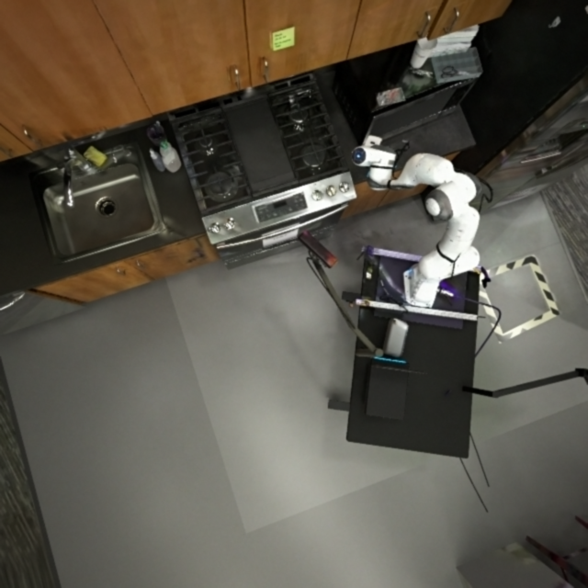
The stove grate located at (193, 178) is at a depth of 6.5 feet.
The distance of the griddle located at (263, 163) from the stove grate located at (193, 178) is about 1.1 feet.
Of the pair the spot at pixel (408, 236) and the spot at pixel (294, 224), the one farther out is the spot at pixel (408, 236).
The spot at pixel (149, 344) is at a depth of 9.1 feet.
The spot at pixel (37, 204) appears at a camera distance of 6.6 feet.
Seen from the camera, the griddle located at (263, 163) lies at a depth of 6.6 feet.
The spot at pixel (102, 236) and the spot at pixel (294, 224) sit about 3.3 feet from each other.
